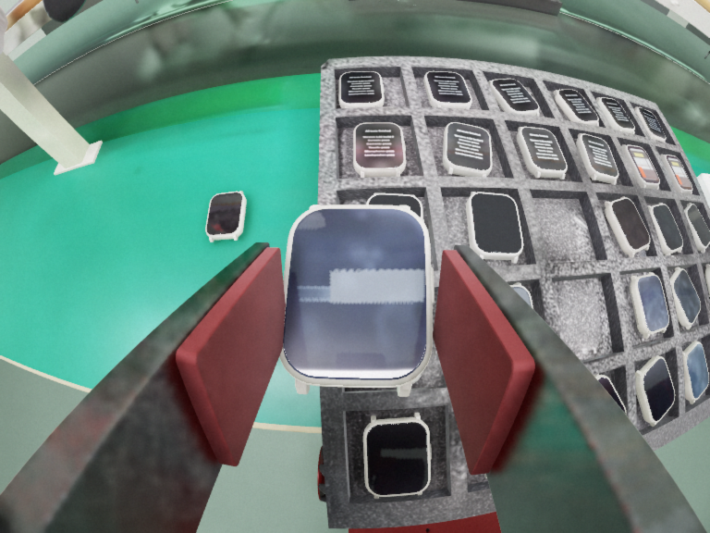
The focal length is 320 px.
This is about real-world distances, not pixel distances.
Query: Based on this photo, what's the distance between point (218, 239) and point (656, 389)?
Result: Approx. 0.398 meters
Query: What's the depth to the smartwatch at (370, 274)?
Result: Approx. 0.078 meters
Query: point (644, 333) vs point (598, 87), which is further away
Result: Point (598, 87)
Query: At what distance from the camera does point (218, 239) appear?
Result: Approx. 0.282 meters
